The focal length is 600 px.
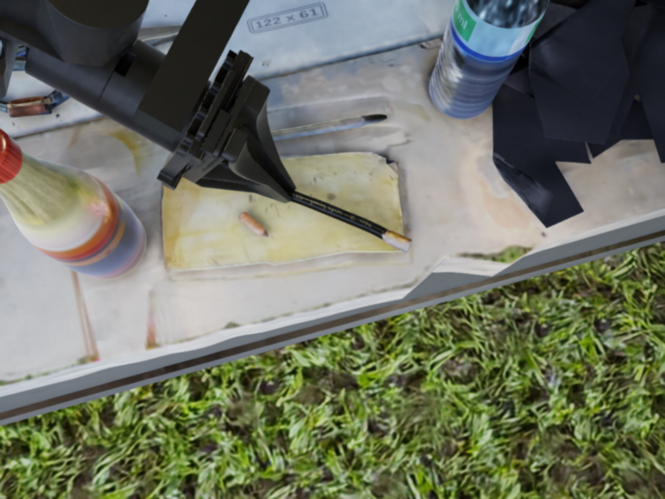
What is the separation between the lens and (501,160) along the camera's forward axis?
531 millimetres

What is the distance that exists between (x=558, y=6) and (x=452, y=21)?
0.499 ft

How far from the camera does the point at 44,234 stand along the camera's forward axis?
1.245ft

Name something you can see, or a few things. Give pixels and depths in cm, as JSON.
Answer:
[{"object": "large scissors", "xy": [12, 110], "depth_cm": 52.9}, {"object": "black pencil", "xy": [369, 227], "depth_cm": 48.8}]

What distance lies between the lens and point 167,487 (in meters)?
1.174

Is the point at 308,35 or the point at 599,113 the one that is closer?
the point at 599,113

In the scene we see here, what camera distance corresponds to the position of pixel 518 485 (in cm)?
119.7

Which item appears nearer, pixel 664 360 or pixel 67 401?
pixel 67 401

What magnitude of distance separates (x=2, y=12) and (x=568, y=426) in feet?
4.007

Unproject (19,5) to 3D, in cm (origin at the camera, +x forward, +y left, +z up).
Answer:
(31.8, 16.6, 12.9)

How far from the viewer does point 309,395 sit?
48.15 inches

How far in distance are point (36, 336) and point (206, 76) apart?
28.8 centimetres

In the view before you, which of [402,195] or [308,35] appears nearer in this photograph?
[402,195]

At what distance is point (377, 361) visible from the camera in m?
1.244

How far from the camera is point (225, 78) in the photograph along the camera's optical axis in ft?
1.278

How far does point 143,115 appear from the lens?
0.319 m

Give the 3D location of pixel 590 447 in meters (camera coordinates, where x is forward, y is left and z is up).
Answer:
(1.219, -0.525, -0.403)

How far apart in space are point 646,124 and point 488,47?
21.3 cm
